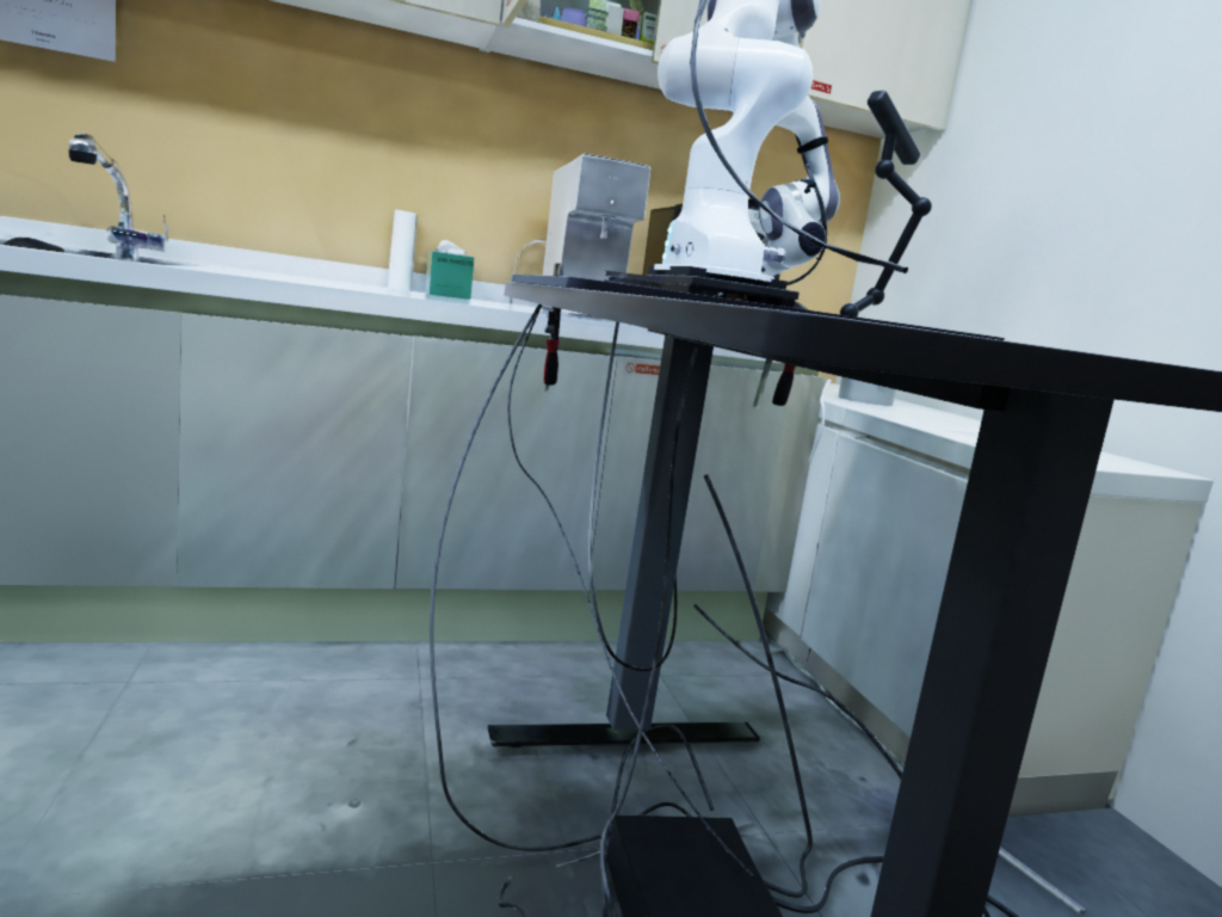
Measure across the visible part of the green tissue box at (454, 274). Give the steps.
Actual size ≈ 13.3 cm
Endpoints: (426, 271), (472, 277)
Apparent size = sqrt((472 - 426)^2 + (277 - 271)^2) = 46 px
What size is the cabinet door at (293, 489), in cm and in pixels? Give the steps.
Actual size ≈ 59.4 cm
Endpoints: (291, 587), (297, 324)
Apparent size = sqrt((297 - 291)^2 + (587 - 324)^2) = 263 px
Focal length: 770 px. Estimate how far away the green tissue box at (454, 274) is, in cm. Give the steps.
Depth = focal length * actual size / apparent size = 770 * 13.3 / 46 = 222.6 cm
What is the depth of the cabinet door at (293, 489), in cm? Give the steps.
Depth = focal length * actual size / apparent size = 770 * 59.4 / 263 = 173.9 cm
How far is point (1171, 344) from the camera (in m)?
1.59
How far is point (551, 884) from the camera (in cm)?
122.0
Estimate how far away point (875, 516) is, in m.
1.79
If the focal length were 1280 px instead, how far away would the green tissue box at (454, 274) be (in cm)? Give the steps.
Depth = focal length * actual size / apparent size = 1280 * 13.3 / 46 = 370.1 cm
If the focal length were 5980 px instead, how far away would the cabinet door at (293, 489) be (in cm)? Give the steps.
Depth = focal length * actual size / apparent size = 5980 * 59.4 / 263 = 1350.6 cm
